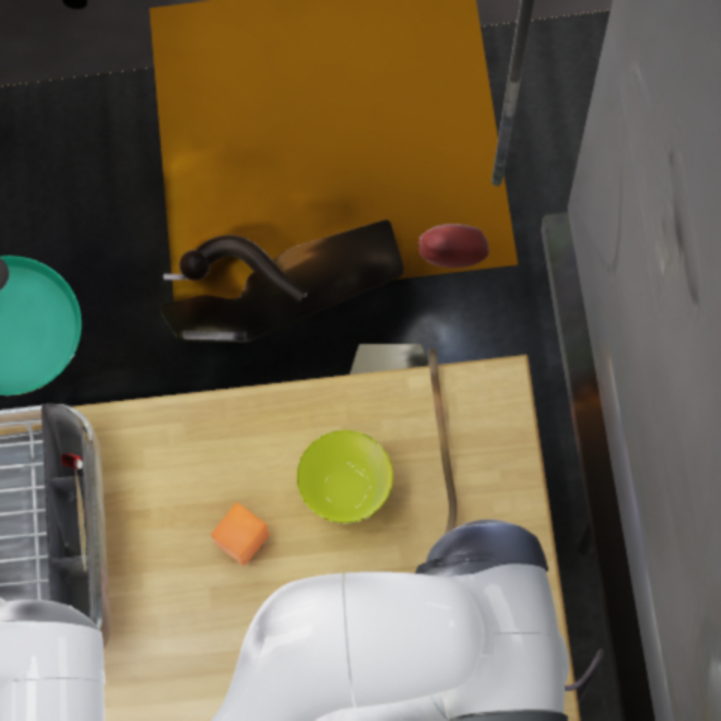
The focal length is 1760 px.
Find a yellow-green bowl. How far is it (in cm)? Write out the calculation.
Pixel: (335, 458)
Endpoints: (296, 476), (393, 476)
Apparent size = 393 - 296 = 97 px
Actual size ≈ 12.0 cm
Distance = focal length × actual size / apparent size = 1760 × 12.0 / 97 = 217.7 cm
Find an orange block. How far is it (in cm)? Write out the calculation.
Pixel: (247, 539)
Endpoints: (225, 552), (255, 515)
Apparent size = √((255 - 225)² + (552 - 515)²) = 48 px
Actual size ≈ 6.1 cm
Distance = focal length × actual size / apparent size = 1760 × 6.1 / 48 = 223.7 cm
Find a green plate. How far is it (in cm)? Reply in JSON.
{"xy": [36, 343], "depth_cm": 222.7}
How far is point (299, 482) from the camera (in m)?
2.181
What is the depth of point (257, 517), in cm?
217.5
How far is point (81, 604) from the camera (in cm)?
214.3
